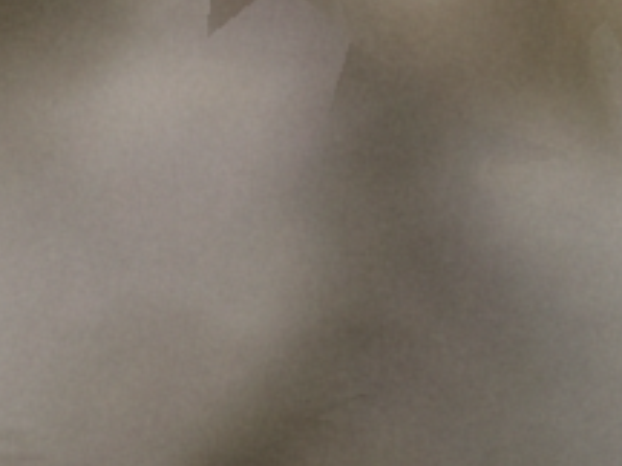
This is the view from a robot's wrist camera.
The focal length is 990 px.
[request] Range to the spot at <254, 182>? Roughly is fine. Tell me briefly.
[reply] The depth is 1 inch.
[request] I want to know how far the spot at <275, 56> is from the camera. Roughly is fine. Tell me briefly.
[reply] It's roughly 1 inch from the lens.
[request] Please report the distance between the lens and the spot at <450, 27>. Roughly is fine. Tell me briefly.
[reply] About 1 inch.
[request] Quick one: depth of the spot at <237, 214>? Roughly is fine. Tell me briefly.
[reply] 1 inch or so.
